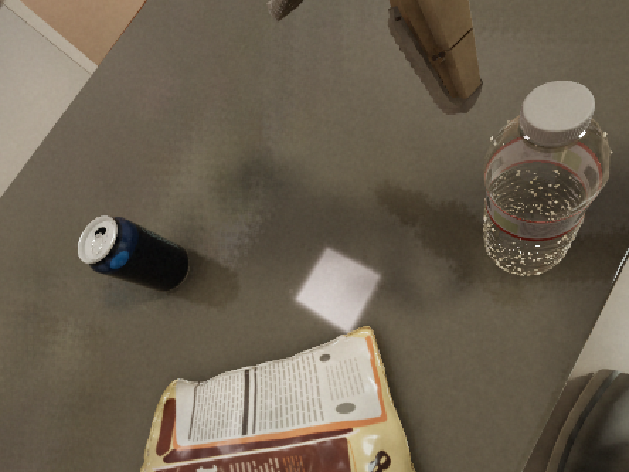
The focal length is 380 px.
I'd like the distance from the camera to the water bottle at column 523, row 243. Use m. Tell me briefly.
Around 0.268 m.
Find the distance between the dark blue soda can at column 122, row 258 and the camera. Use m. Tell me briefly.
The depth is 0.400 m.
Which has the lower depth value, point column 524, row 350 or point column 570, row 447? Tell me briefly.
Point column 524, row 350 is closer.
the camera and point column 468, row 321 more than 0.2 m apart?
yes
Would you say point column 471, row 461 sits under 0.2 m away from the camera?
no
